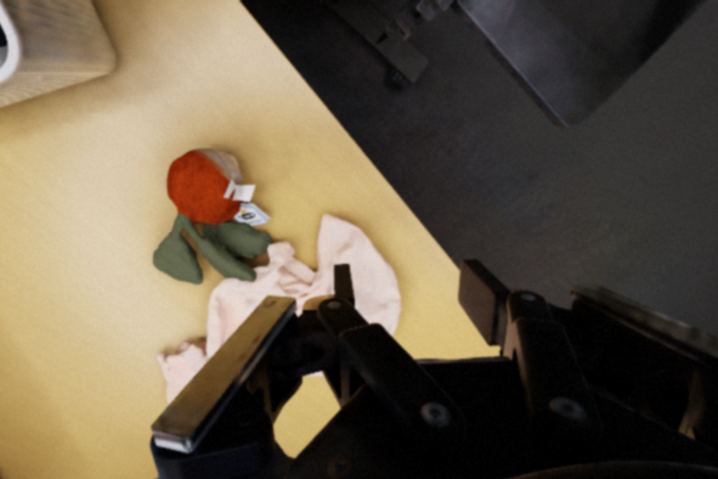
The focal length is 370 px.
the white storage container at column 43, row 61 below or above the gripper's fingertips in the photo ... above
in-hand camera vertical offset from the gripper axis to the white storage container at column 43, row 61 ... 10.7 centimetres up
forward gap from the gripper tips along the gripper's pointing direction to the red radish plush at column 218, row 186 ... 21.1 centimetres
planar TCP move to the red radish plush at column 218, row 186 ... 14.6 centimetres left / 0.7 centimetres up
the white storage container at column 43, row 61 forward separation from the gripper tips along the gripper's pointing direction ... 13.9 centimetres
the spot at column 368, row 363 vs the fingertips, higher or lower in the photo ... lower
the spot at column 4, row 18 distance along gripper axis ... 10.3 centimetres
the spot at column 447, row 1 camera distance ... 26.1 centimetres
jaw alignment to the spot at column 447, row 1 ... 5.0 centimetres right / 14.7 centimetres up
